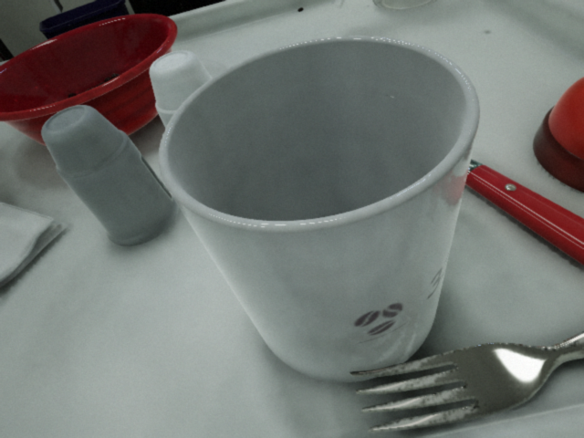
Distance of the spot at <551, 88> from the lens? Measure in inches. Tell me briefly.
Depth: 8.7 inches.
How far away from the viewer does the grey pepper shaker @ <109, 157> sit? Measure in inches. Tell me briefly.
Around 6.7 inches.
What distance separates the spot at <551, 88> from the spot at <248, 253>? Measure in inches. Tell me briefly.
Approximately 9.6 inches.
